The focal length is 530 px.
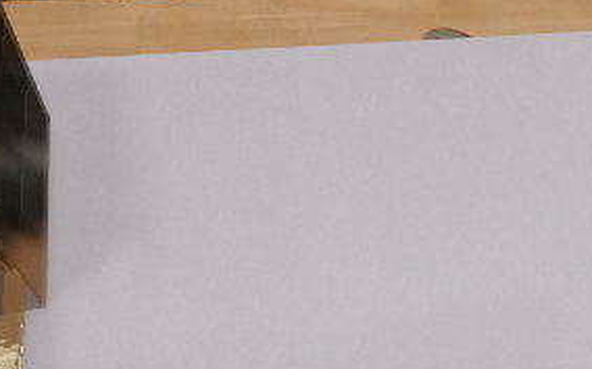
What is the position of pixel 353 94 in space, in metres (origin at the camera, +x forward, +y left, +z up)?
(0.378, -0.042, 0.063)

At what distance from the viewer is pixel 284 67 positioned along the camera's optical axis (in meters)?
0.390

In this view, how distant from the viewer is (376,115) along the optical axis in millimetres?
367

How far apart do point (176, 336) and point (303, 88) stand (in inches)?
7.74

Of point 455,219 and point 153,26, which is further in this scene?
point 153,26

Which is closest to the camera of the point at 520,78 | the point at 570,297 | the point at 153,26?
the point at 570,297

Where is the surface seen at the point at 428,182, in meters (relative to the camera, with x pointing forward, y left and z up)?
(0.332, -0.085, 0.001)

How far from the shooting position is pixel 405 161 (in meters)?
0.342

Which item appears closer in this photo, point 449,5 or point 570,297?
point 570,297

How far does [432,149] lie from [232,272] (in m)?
0.160

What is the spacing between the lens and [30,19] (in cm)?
43.3

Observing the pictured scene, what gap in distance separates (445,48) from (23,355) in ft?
1.159

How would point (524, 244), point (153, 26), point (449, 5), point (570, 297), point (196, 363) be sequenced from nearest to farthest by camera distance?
1. point (196, 363)
2. point (570, 297)
3. point (524, 244)
4. point (153, 26)
5. point (449, 5)

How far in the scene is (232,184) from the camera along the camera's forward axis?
0.320 meters

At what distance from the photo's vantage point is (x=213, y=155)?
333mm

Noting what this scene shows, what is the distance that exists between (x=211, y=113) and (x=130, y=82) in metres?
0.060

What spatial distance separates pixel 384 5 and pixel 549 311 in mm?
319

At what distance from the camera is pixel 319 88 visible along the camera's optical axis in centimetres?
37.9

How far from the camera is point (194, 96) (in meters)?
0.364

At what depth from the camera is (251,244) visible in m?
0.294

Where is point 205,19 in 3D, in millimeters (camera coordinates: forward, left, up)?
(452, 73, 135)

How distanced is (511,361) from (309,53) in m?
0.258

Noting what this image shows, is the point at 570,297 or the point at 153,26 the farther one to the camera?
the point at 153,26
